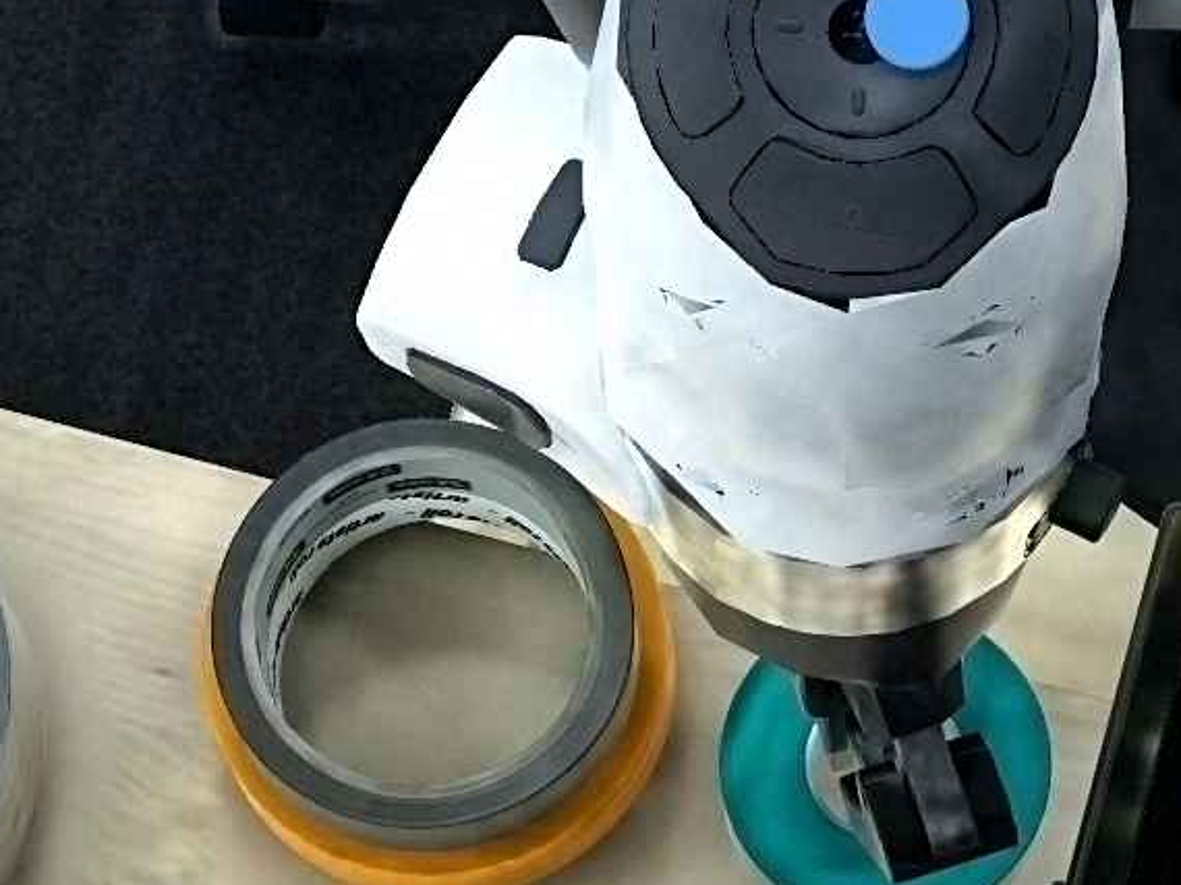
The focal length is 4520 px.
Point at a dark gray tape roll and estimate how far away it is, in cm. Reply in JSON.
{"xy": [351, 477], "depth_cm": 101.2}
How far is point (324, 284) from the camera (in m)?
2.013
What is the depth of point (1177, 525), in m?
0.624
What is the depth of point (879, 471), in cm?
72.0
